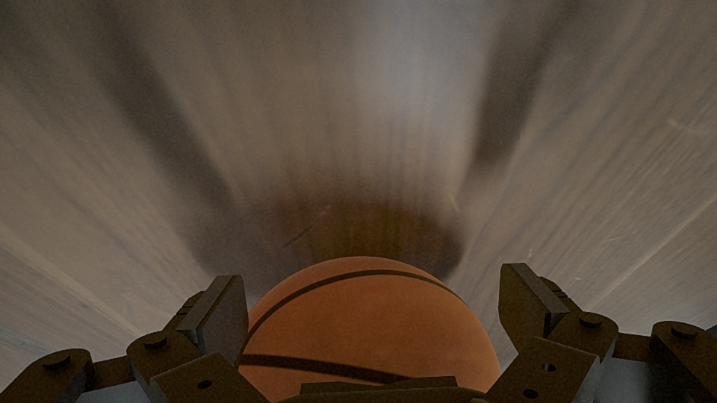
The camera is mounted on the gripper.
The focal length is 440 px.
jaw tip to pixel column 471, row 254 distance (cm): 7.1
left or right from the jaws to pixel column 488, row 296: right
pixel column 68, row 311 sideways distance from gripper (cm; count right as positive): -16.6
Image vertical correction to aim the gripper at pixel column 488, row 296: down
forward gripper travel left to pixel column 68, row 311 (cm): 8.4
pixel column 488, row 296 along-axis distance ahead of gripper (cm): 8.5
